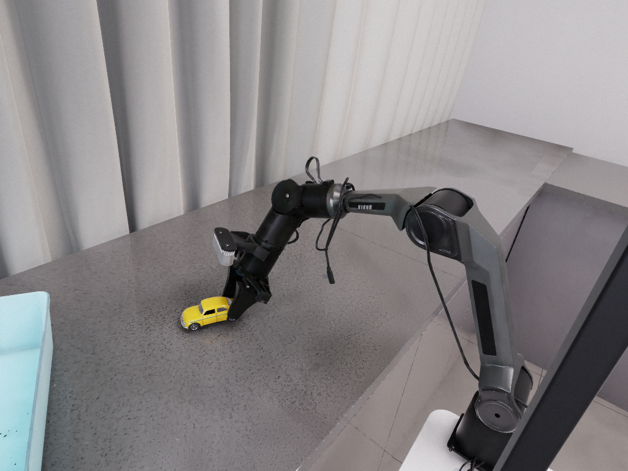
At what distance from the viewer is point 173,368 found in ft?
2.173

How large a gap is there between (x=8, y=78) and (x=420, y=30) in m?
1.538

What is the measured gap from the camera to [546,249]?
5.838ft

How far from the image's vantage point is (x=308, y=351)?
28.72 inches

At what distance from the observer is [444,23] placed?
1.907m

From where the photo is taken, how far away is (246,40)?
1037 millimetres

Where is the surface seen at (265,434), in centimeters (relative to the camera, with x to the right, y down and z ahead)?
(-6.7, 27.5, 58.3)

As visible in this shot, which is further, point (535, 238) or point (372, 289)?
point (535, 238)

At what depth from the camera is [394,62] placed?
168.6 cm

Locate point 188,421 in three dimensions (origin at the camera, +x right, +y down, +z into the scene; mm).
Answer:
(-175, 259, 587)

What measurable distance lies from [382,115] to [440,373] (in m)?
1.064

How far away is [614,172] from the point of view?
191.3 centimetres

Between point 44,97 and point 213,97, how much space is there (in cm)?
35.1

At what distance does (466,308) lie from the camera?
1.443 meters

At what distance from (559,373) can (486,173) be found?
157.8 centimetres

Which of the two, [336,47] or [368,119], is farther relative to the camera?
[368,119]

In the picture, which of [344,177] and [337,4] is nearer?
[337,4]
